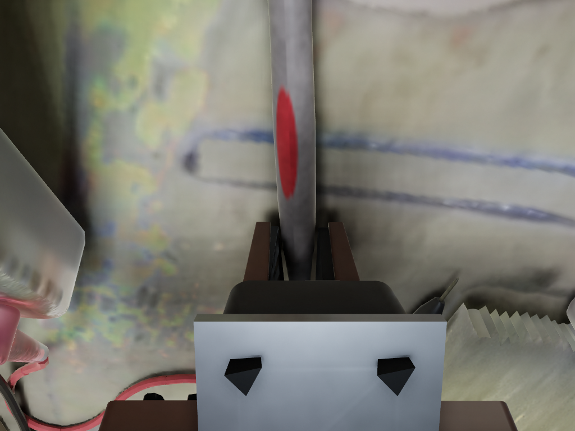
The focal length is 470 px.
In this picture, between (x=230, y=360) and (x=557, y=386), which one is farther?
(x=557, y=386)

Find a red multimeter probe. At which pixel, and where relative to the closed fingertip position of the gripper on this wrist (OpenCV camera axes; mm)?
[285, 45], offset (-4, -50, -41)

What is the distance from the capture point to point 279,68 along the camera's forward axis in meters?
0.105

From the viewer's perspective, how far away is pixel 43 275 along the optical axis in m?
0.115

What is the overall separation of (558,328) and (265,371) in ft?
0.518

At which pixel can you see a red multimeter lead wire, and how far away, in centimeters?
(160,379), 18.8 centimeters

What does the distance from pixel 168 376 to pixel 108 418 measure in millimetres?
114

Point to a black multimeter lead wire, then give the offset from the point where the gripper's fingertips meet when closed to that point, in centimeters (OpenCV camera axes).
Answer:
(17, 409), offset (-11.7, 6.8, 5.4)

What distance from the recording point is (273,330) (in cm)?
5.0

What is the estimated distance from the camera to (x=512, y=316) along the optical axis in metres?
0.171

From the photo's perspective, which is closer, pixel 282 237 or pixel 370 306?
pixel 370 306

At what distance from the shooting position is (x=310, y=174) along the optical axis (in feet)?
0.394

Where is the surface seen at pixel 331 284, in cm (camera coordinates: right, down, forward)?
(0.6, 1.0, 6.5)

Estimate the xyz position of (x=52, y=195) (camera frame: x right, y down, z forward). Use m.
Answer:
(-0.059, -0.005, 0.116)

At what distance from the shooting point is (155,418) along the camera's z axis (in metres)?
0.080

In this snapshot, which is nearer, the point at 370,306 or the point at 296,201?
the point at 370,306

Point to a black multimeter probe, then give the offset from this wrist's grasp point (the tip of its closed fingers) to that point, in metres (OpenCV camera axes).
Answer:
[429,307], offset (0.046, 0.019, 0.021)

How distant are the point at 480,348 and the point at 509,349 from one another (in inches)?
0.41

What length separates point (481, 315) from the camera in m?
0.167

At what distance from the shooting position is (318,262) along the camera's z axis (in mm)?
131

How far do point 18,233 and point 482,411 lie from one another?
99 millimetres
